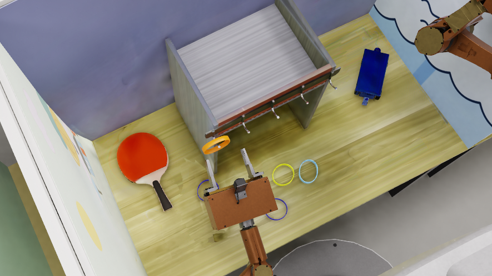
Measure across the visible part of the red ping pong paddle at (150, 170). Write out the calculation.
True span ≈ 12.6 cm
Edge pixels: (138, 183), (167, 154)
Apparent span = √((167 - 138)² + (183 - 154)²) = 41 px
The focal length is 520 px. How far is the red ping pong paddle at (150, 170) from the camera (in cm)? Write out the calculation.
Distance from the camera = focal length · true span / apparent span = 520 · 12.6 / 41 = 159.8 cm
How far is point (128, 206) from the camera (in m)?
1.568
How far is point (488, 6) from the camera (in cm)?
92.8
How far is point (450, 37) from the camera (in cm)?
100.3
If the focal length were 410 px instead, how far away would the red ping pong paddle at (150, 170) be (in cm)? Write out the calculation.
Distance from the camera = focal length · true span / apparent span = 410 · 12.6 / 41 = 126.0 cm
